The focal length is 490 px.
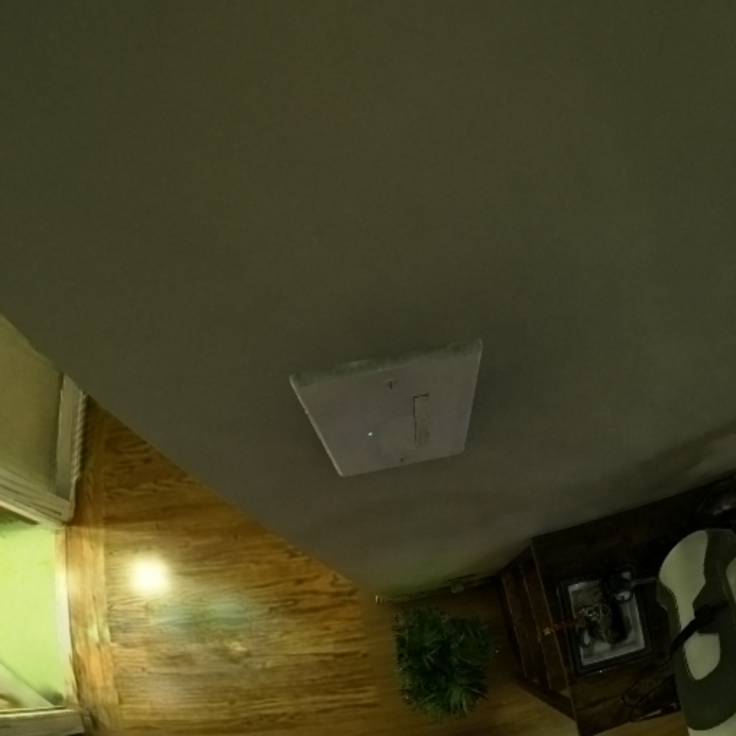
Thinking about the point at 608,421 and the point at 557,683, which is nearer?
the point at 608,421

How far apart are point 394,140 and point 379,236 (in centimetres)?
3.3

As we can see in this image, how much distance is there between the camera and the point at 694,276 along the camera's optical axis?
179mm

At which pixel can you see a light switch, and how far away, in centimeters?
[375, 388], 21.0 centimeters

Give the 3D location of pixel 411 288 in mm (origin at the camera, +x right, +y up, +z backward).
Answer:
(14, 27, -165)

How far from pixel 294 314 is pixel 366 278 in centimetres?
2.9

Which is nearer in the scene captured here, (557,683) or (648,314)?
(648,314)

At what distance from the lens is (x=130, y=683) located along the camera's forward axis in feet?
4.270

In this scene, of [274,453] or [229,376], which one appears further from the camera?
[274,453]

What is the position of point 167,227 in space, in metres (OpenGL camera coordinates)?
(-0.055, 0.039, -0.125)

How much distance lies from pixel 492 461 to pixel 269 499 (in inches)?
6.39

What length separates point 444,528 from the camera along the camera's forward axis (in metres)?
0.528

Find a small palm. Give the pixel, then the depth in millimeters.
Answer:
(446, 673), 886 millimeters

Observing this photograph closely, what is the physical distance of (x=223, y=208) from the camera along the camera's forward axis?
0.123 meters

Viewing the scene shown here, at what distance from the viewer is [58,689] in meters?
1.291

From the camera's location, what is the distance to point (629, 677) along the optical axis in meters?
0.584

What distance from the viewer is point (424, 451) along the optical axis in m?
0.287

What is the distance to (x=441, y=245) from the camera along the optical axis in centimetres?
14.9

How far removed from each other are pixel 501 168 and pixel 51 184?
0.119 metres
